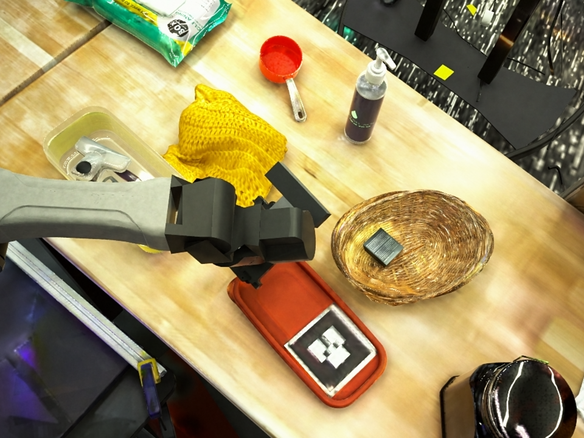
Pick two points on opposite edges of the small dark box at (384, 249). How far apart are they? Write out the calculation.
True size ≈ 4.8 cm
Opposite edges: (371, 236), (394, 258)
Apparent size = √((394 − 371)² + (258 − 236)²) = 32 px
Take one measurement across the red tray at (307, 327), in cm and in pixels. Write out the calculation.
True size ≈ 12.0 cm
Opposite edges: (278, 354), (340, 298)
Apparent size = √((340 − 278)² + (354 − 298)²) = 84 px
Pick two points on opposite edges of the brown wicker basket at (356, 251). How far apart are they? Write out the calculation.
True size ≈ 16.3 cm
Opposite edges: (389, 195), (430, 298)
Apparent size = √((430 − 389)² + (298 − 195)²) = 111 px
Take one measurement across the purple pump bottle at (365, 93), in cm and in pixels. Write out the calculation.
True size ≈ 4.7 cm
Opposite edges: (354, 90), (383, 100)
Apparent size = √((383 − 354)² + (100 − 90)²) = 31 px
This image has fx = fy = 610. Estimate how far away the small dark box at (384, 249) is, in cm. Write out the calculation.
Depth = focal length × true size / apparent size = 610 × 4.8 / 32 = 91.5 cm
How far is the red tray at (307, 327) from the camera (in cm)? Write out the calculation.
Depth = focal length × true size / apparent size = 610 × 12.0 / 84 = 87.1 cm
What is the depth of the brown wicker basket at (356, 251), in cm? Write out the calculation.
Depth = focal length × true size / apparent size = 610 × 16.3 / 111 = 89.6 cm
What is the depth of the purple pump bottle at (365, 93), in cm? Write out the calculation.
Depth = focal length × true size / apparent size = 610 × 4.7 / 31 = 92.5 cm
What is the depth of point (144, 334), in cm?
179.3
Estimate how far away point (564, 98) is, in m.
2.087
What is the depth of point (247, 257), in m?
0.690
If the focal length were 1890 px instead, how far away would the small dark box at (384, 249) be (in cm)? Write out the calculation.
Depth = focal length × true size / apparent size = 1890 × 4.8 / 32 = 283.5 cm
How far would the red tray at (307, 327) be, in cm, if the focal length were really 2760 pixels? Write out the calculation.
Depth = focal length × true size / apparent size = 2760 × 12.0 / 84 = 394.3 cm
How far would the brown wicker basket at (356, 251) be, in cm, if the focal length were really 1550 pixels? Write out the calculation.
Depth = focal length × true size / apparent size = 1550 × 16.3 / 111 = 227.6 cm
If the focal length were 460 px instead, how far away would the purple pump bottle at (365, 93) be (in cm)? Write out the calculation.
Depth = focal length × true size / apparent size = 460 × 4.7 / 31 = 69.7 cm
